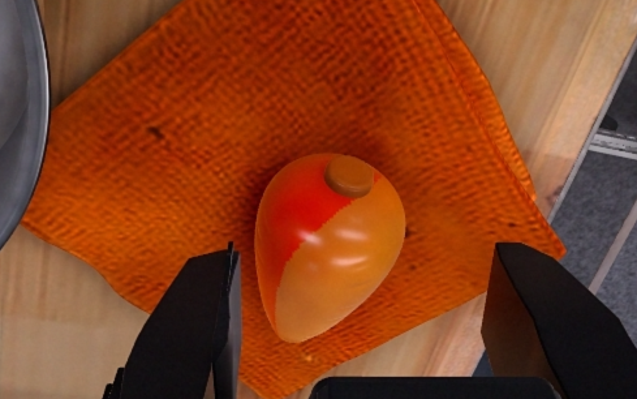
Can you estimate how far the spot at [511, 337] is from the orange carrot at [314, 239]? Report lengths in centimeters. Roughly is fine.
approximately 4 cm

Can you estimate how far the spot at [47, 237] is from the spot at [248, 185]? Report lengths in centimeters. Roughly is fine.
approximately 5 cm

Can you estimate how far the spot at [448, 291] is from the spot at [160, 13]? Report lengths in centimeters. Roughly is fine.
approximately 10 cm

